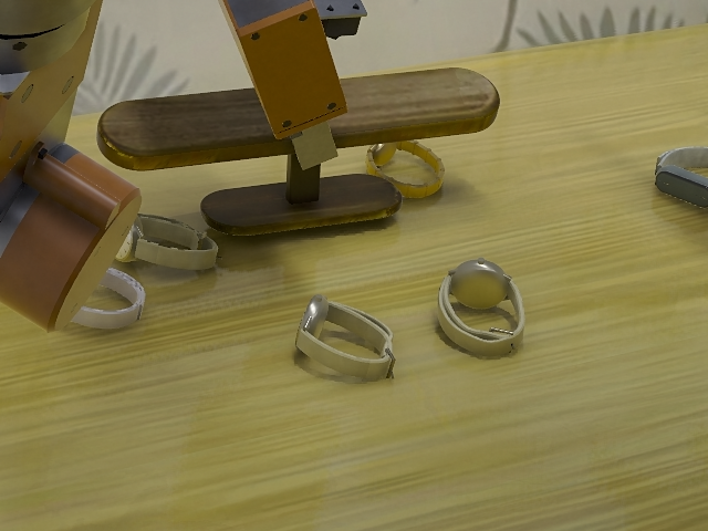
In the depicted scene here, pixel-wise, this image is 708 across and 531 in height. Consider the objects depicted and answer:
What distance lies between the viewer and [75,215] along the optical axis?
646mm

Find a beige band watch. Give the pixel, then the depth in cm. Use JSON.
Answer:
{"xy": [352, 366], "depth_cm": 99.7}

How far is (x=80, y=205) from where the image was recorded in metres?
0.64

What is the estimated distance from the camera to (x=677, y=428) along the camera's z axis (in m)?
0.98

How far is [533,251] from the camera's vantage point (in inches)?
44.90

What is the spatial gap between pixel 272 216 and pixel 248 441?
222 millimetres

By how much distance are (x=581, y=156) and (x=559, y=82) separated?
127 millimetres

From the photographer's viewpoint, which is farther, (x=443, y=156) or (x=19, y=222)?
(x=443, y=156)

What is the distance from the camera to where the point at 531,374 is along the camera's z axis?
1016 mm

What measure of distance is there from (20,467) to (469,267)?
0.948 ft

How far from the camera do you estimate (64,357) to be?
1010 millimetres

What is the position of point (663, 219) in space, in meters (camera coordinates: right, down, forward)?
(0.200, -0.030, 1.186)

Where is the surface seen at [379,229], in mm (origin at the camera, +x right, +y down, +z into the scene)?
(16, -23, 1157)

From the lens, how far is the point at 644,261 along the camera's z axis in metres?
1.14

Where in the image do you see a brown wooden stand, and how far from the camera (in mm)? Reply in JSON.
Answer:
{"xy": [135, 126], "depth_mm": 1089}

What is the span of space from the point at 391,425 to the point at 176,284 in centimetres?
18.7

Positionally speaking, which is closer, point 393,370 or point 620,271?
point 393,370

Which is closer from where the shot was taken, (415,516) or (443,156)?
(415,516)

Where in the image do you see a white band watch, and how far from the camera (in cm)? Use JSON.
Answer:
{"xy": [82, 316], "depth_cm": 102.7}

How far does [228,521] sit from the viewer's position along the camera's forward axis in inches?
34.96

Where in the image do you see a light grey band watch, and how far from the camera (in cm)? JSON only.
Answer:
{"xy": [690, 193], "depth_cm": 119.9}
